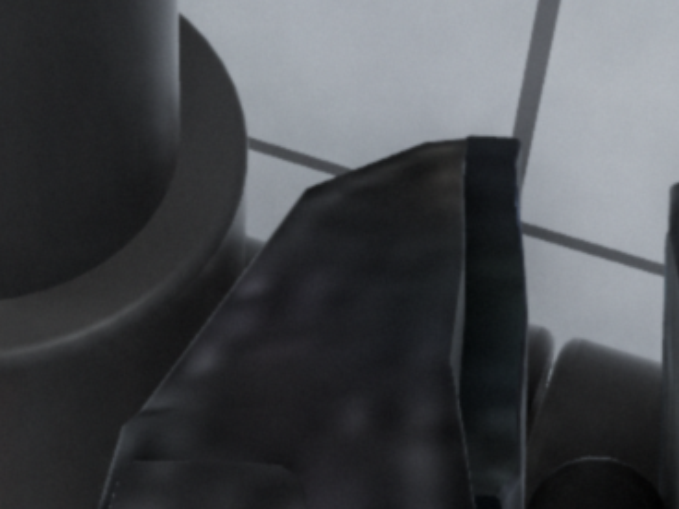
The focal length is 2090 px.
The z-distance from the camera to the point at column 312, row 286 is 101 mm.
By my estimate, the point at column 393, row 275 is 100 mm from the camera.
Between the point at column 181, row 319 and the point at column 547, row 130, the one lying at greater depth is the point at column 547, row 130.
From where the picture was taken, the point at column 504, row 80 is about 150 mm away.
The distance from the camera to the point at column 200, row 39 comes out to 134 mm.
